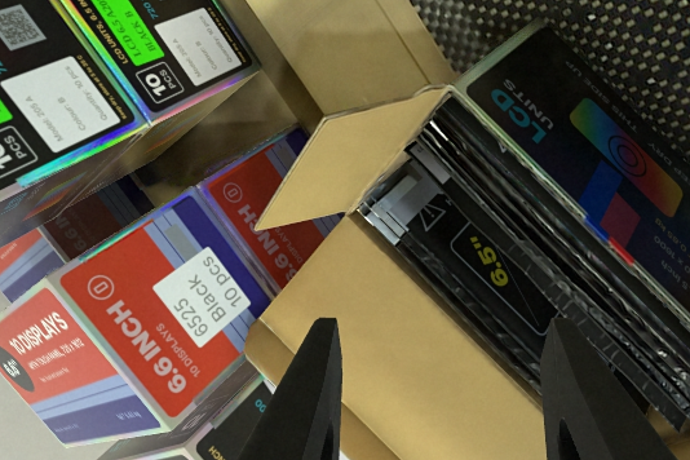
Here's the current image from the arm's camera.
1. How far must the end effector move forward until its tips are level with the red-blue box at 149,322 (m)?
about 0.138 meters
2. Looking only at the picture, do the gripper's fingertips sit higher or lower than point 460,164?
lower
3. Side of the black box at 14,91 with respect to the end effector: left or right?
left
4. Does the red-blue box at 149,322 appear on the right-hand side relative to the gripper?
no
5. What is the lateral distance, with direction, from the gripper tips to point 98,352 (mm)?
157 millimeters to the left
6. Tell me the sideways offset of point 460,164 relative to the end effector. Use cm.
1.5 centimeters to the right
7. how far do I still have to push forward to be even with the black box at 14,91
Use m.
about 0.212 meters
